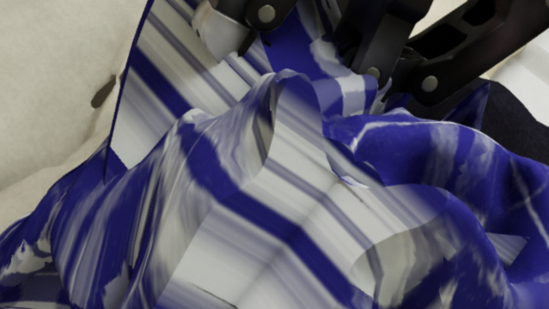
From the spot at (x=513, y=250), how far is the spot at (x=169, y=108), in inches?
4.2
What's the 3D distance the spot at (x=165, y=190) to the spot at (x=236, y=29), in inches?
2.1
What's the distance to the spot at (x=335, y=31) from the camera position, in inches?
12.9
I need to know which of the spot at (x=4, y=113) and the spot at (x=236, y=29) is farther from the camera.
spot at (x=4, y=113)
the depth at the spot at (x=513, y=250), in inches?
11.6
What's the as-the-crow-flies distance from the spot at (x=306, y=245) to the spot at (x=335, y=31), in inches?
3.5
